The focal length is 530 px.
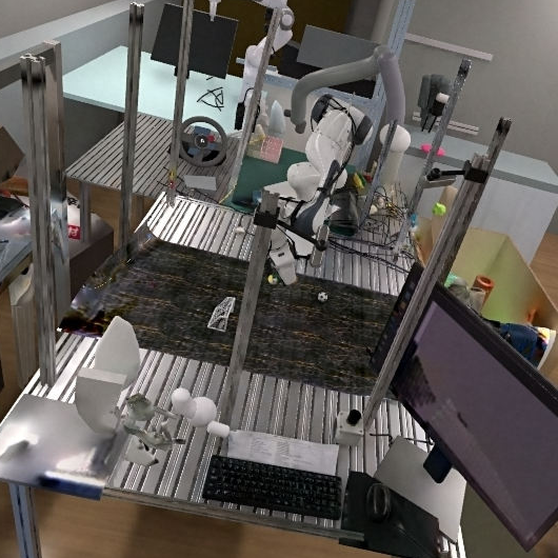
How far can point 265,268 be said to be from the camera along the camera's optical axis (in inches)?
66.49

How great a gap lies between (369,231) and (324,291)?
678mm

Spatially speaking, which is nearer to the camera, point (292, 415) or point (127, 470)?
point (127, 470)

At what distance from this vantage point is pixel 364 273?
7.400 feet

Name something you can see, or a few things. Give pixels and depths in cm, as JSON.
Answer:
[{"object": "keyboard", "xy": [250, 486], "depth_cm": 132.1}, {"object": "stop switch", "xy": [353, 431], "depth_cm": 147.1}, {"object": "mouse", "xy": [379, 509], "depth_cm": 130.3}, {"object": "white printed paper sheet", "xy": [247, 440], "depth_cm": 144.4}]

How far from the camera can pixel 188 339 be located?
68.07 inches

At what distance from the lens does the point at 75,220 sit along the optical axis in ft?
9.626

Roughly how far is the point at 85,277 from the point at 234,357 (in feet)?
6.154

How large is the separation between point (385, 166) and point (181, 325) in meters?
1.620

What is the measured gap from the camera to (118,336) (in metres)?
1.240

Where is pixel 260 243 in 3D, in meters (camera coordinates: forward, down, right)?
(1.055, -0.070, -0.035)

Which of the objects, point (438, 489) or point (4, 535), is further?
point (4, 535)

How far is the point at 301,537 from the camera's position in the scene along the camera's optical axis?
2.034 meters

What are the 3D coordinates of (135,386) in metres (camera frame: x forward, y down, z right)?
(1.537, 0.305, -0.403)

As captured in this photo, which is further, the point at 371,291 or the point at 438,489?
the point at 371,291

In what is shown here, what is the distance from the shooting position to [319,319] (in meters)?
1.938

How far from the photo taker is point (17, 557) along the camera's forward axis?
71.71 inches

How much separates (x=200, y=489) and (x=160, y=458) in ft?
0.430
